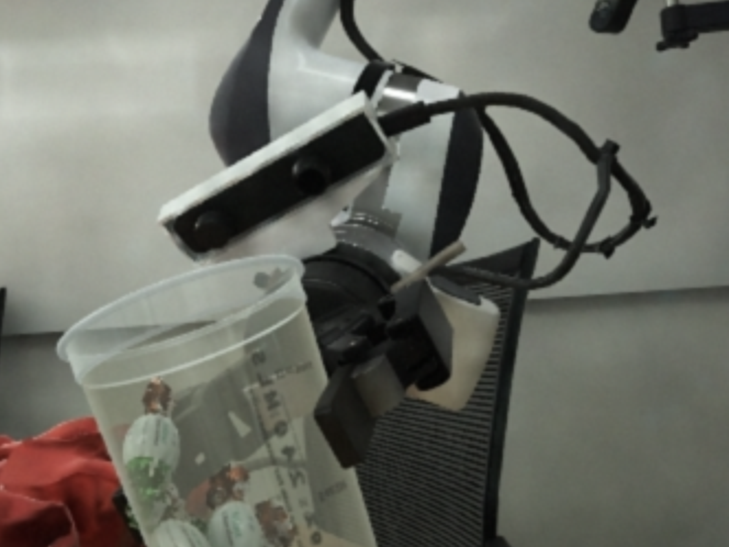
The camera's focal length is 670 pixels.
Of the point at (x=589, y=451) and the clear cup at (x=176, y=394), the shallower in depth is the clear cup at (x=176, y=394).
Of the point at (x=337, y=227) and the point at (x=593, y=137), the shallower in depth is the point at (x=337, y=227).
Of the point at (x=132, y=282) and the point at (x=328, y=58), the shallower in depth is the point at (x=328, y=58).
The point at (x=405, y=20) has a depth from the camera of 1.26 metres.
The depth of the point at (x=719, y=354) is 1.33 metres.
